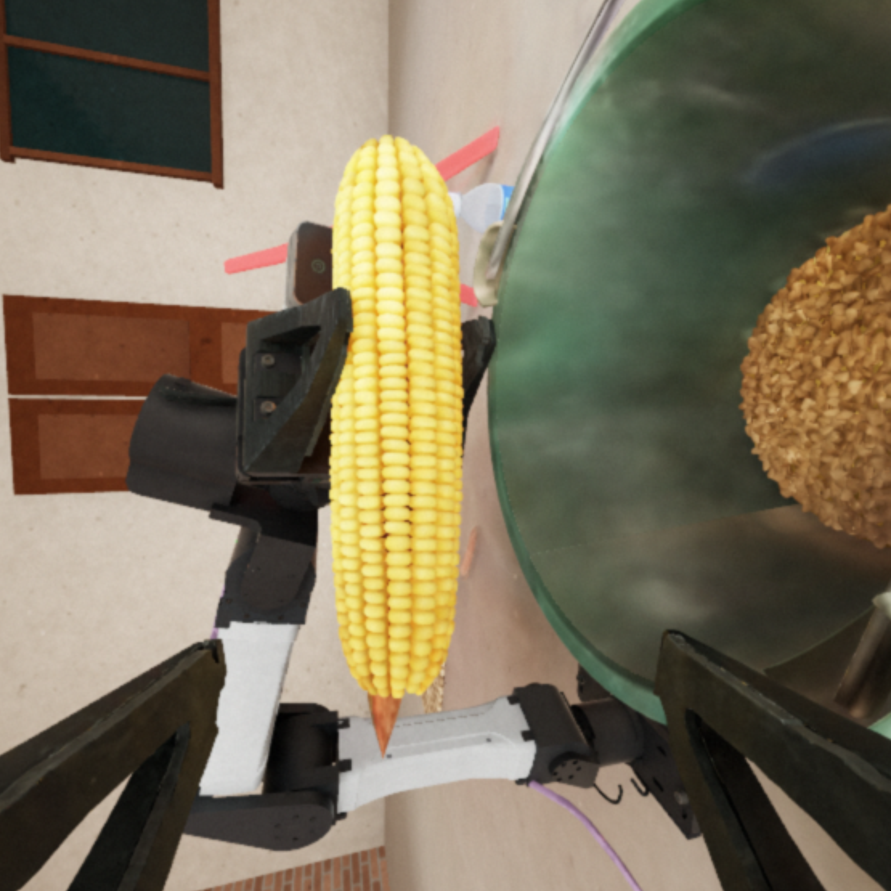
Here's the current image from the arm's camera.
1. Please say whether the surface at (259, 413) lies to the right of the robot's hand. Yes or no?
no
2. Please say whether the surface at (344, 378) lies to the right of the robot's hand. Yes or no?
no
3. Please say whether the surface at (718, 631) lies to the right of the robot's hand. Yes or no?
yes
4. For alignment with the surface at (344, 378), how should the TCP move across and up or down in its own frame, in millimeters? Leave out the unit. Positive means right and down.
-31, -45
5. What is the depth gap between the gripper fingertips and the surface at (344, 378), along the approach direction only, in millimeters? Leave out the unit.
74
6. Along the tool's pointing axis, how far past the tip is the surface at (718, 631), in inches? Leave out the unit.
4.2
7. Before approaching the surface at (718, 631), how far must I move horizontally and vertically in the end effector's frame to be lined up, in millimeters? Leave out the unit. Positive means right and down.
146, 95
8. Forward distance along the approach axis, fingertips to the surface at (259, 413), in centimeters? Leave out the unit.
9.6
